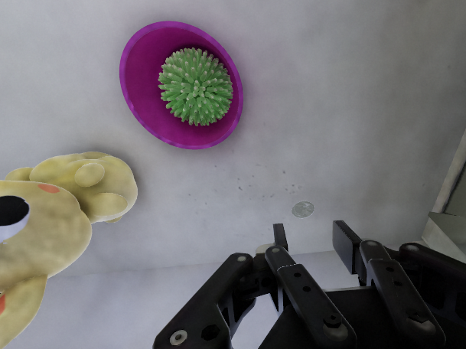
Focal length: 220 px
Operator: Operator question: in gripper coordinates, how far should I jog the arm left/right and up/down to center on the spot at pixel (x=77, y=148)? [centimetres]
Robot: Left by 16.6 cm and up by 6.3 cm.
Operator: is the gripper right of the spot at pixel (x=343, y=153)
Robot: Nope.
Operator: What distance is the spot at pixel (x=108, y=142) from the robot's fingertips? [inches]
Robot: 6.2 in.
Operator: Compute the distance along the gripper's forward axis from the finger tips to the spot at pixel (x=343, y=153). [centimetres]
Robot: 1.6 cm.
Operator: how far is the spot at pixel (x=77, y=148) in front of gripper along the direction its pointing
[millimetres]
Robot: 11 mm.
